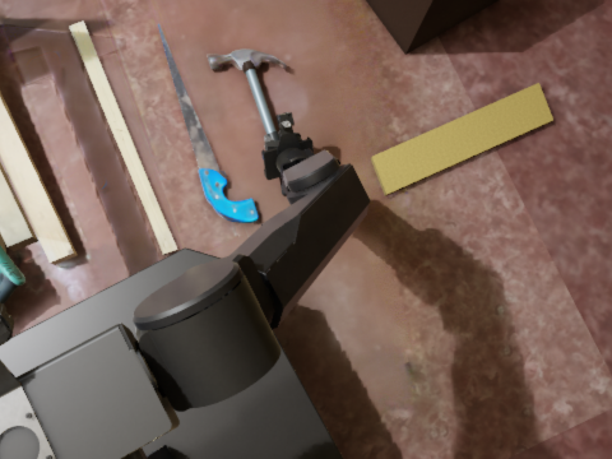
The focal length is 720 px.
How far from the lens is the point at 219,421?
1126mm

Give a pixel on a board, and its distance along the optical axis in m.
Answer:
(409,170), 1.512 m

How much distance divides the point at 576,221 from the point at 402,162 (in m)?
0.390

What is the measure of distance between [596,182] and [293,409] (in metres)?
0.857

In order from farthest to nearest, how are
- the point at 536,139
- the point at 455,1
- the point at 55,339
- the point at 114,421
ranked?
the point at 536,139 > the point at 455,1 > the point at 55,339 > the point at 114,421

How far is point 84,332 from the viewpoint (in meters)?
1.136

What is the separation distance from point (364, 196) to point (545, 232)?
638 millimetres

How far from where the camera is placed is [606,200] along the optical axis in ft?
5.111

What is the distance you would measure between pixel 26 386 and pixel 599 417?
117.2 cm

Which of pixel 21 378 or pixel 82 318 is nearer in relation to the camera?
pixel 21 378

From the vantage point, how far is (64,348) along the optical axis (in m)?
1.127

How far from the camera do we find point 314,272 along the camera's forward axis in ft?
2.866

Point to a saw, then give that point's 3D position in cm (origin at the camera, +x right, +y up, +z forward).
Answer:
(218,181), at (-17.8, 9.7, 146.2)

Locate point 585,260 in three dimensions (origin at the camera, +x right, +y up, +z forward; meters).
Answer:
(0.581, -0.065, 1.521)

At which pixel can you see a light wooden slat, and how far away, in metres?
(161,230), 1.435 metres

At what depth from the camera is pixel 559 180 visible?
5.111 ft

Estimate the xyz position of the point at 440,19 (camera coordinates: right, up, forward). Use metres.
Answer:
(0.280, 0.437, 1.515)

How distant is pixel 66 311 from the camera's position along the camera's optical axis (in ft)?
3.742

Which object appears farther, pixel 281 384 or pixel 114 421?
pixel 281 384

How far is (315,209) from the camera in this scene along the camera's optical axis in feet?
3.004
